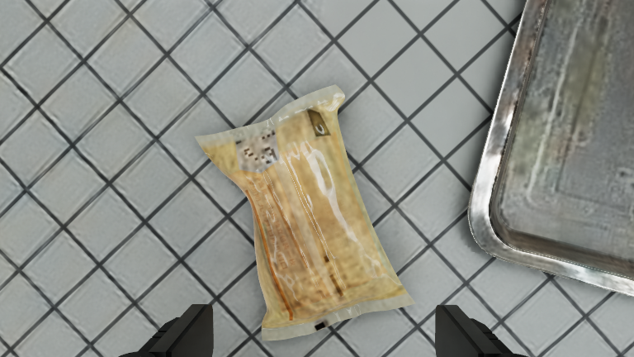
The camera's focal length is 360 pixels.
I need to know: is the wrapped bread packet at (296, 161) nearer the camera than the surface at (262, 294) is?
yes
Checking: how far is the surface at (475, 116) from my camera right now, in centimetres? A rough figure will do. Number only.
25
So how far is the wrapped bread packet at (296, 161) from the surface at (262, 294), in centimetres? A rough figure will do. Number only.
11
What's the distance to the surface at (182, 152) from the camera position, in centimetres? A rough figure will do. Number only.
26
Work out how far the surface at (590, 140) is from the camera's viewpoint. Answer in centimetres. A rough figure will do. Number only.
25
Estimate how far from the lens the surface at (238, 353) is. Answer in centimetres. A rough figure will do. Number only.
26
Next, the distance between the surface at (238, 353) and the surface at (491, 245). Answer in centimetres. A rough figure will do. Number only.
20
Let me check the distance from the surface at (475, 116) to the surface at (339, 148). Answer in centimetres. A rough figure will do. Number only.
10
